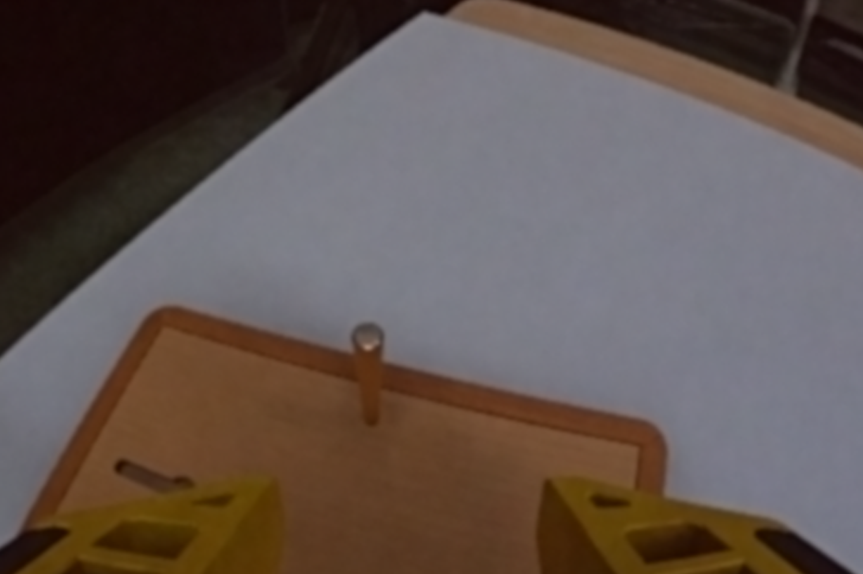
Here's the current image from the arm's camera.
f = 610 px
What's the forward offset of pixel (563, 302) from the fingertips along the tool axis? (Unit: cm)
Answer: 13.2 centimetres
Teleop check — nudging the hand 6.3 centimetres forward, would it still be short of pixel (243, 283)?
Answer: Yes
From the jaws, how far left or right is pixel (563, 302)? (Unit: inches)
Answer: 2.3 inches to the right
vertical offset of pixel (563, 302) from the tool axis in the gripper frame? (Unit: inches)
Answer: 1.1 inches down
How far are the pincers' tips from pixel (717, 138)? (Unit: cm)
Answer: 27.7 centimetres
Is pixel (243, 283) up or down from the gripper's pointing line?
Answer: Down
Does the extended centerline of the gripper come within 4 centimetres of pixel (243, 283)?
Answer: No
